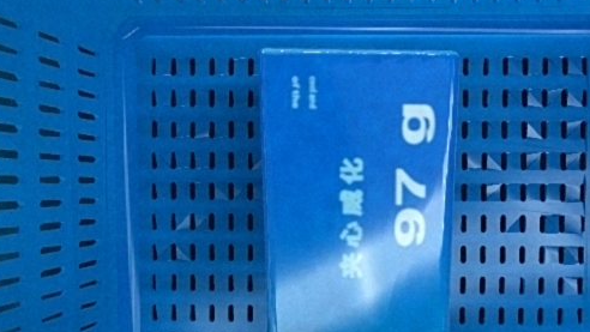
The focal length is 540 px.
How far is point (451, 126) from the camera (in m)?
0.14
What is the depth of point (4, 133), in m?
0.16
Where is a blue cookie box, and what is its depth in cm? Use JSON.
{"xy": [391, 197], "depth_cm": 14.2}
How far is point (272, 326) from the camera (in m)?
0.15
